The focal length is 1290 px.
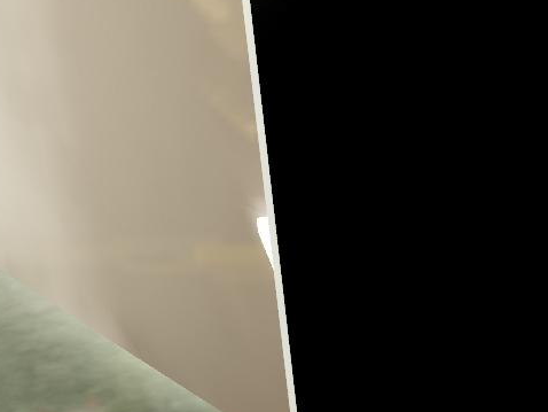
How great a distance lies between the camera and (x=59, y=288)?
4097mm

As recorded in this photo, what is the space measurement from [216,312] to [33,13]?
1.035 meters

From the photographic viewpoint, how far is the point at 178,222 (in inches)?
128.60

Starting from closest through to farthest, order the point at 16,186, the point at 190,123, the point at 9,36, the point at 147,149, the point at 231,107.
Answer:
1. the point at 231,107
2. the point at 190,123
3. the point at 147,149
4. the point at 9,36
5. the point at 16,186

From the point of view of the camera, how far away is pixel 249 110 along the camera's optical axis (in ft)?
9.179

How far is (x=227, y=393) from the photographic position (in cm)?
329.9

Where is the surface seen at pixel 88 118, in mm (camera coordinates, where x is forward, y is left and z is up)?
(3535, 508, 239)

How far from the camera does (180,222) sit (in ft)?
10.681

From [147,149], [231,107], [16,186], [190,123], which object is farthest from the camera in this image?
[16,186]

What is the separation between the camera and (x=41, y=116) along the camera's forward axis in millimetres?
3819

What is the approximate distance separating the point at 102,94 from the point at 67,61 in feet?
0.638

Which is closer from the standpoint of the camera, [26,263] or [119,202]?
[119,202]

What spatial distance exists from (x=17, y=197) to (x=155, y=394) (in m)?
1.011

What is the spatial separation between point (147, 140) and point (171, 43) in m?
0.363

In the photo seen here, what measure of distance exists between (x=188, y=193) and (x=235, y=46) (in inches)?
21.20

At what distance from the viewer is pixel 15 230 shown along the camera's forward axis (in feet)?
14.059

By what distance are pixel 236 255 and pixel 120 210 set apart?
594 mm

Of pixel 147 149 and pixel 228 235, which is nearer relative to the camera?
pixel 228 235

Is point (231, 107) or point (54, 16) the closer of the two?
point (231, 107)

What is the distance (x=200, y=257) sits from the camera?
3.220m

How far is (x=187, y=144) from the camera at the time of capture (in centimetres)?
309.5

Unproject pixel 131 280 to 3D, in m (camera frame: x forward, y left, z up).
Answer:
(3.610, 0.400, -0.209)

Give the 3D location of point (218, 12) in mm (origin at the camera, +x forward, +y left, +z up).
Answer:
(2772, 120, 417)
